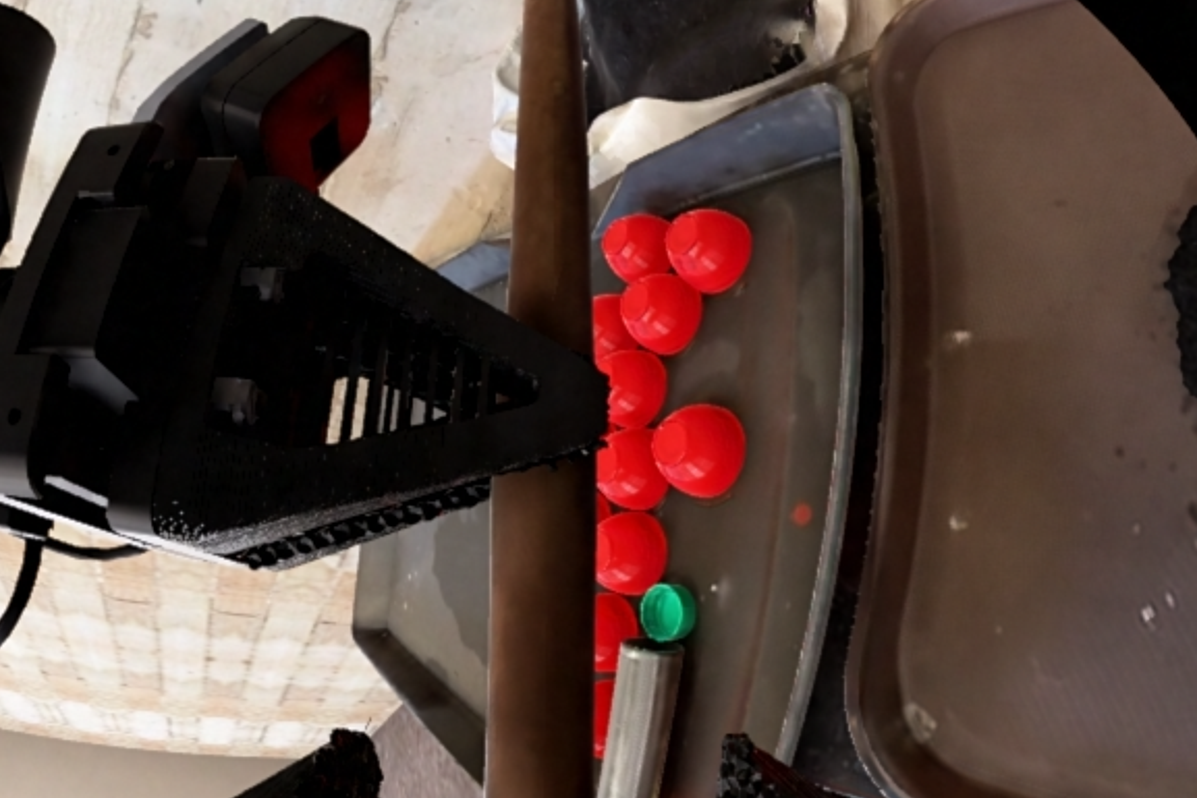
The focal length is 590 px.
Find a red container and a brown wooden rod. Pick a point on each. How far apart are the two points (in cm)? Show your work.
Red container: pixel (671, 305), depth ≈ 26.2 cm
Brown wooden rod: pixel (523, 776), depth ≈ 9.6 cm
Difference across the image ≈ 15.0 cm
Depth difference = 26.2 - 9.6 = 16.6 cm
Distance = √(difference across the image² + depth difference²) = √(15.0² + 16.6²) = 22.4 cm
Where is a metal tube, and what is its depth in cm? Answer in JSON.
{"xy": [644, 676], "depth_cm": 23.5}
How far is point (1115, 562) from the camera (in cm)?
10.6
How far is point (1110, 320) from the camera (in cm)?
11.0
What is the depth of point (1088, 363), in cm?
11.7
